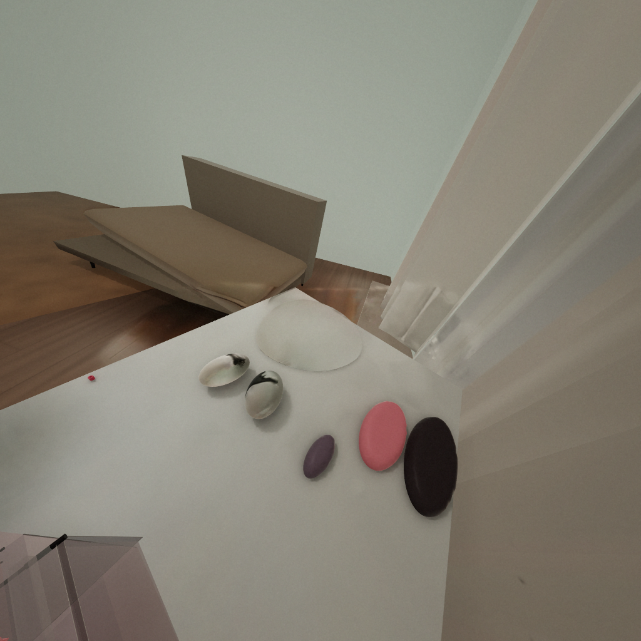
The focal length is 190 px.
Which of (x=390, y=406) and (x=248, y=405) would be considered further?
(x=390, y=406)

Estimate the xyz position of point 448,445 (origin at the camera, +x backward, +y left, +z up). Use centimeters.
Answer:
(-27.6, -18.9, -18.4)

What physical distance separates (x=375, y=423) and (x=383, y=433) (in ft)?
0.052

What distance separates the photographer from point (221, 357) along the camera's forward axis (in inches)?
11.09

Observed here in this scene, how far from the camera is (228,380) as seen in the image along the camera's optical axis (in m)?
0.275

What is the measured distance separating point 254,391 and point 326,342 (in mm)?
194

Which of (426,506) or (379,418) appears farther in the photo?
(379,418)

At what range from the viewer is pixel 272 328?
0.405m

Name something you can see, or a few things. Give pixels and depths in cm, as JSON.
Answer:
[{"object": "translucent whitish disc", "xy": [315, 342], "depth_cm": 40.2}, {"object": "small mauve toy", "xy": [326, 444], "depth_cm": 24.3}, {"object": "pink toy", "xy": [384, 425], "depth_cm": 27.9}]

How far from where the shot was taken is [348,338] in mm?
434

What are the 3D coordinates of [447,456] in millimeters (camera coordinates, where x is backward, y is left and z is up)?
(-265, -180, -191)

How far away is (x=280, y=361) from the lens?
34.5cm

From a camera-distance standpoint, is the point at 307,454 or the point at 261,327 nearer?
the point at 307,454

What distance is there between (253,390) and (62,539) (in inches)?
6.40

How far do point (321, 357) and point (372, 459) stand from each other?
18.0 cm

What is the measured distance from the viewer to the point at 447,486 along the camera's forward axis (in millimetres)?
237

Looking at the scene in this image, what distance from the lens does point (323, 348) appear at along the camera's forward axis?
15.42 inches

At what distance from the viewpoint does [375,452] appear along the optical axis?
24.8 centimetres
